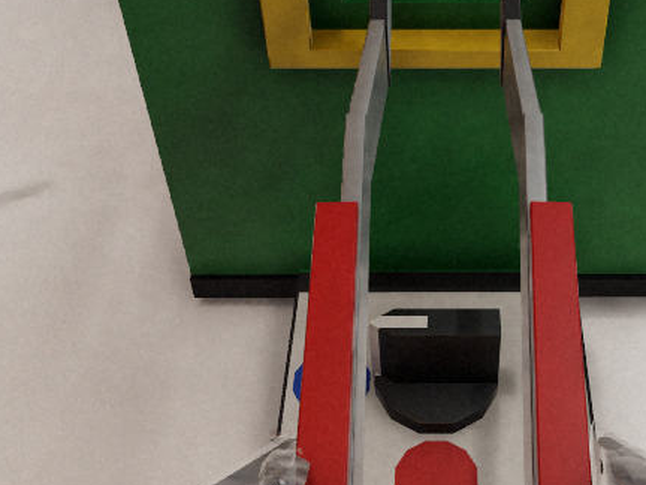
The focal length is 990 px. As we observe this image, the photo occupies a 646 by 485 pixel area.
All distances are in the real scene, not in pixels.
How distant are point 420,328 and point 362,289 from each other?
105mm

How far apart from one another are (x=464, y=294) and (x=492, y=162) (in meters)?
0.042

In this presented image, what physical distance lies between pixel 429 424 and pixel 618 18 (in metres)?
0.103

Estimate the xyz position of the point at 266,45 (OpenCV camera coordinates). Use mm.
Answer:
(-12, -42, 212)

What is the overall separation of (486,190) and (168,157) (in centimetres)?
7.9

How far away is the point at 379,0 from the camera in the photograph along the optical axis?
0.542ft

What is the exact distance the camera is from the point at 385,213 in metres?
0.259

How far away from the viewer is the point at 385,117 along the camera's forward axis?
0.234 metres

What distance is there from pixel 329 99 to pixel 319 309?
119 millimetres

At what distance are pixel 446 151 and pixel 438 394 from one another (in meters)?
0.058

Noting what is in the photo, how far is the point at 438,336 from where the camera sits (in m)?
0.230

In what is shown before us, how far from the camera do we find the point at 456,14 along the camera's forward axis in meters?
0.210

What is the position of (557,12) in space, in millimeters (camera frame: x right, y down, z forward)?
(50, -49, 207)

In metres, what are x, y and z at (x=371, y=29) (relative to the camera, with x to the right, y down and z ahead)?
(0.008, -0.035, 0.160)

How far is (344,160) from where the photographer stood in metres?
0.139

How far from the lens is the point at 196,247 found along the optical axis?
27.5cm

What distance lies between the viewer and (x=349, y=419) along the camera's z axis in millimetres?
109

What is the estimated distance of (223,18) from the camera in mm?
217
